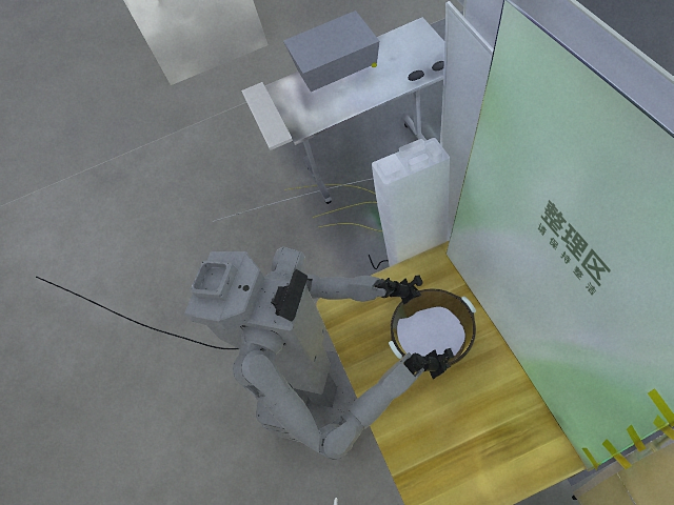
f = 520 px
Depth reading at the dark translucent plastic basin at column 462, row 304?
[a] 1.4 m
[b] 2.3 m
[b]
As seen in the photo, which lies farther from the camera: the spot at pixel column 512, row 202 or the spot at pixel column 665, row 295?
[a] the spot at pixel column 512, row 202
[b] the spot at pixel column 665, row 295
[a]
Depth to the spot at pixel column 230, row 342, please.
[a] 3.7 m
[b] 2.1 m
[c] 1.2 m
[b]
